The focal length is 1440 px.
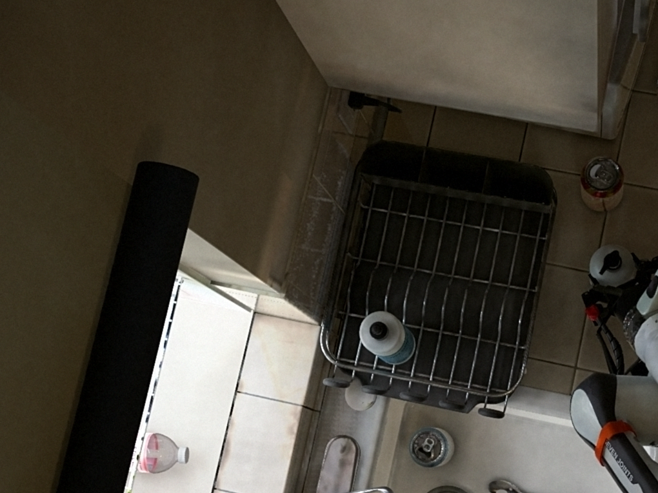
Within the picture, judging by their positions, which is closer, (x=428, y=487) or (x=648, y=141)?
(x=648, y=141)

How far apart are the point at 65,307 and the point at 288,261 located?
2.499 feet

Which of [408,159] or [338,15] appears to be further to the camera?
[408,159]

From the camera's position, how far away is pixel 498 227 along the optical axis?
7.525 feet

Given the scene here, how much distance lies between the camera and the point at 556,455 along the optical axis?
2427 millimetres

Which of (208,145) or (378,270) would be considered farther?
(378,270)

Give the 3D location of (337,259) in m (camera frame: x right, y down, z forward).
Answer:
(0.013, 0.020, 2.233)

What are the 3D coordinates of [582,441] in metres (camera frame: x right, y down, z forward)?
(0.428, 0.329, 2.422)

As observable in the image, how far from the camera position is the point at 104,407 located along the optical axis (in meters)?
1.297

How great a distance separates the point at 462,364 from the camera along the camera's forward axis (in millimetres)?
2265

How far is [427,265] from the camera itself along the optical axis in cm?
230.3

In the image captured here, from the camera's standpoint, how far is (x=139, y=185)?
4.378 feet

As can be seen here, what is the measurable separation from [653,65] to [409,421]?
2.393ft

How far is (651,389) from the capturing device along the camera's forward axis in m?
1.935

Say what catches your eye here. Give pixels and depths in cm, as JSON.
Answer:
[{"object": "utensil holder", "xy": [389, 159], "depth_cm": 229.2}, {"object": "dish rack", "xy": [470, 256], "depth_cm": 229.4}, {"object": "aluminium can", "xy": [425, 451], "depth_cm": 236.1}, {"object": "faucet", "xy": [335, 462], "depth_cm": 228.8}]

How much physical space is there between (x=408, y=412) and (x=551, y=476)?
0.878ft

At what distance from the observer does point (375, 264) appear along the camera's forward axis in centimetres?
231.8

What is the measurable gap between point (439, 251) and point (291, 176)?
0.447 metres
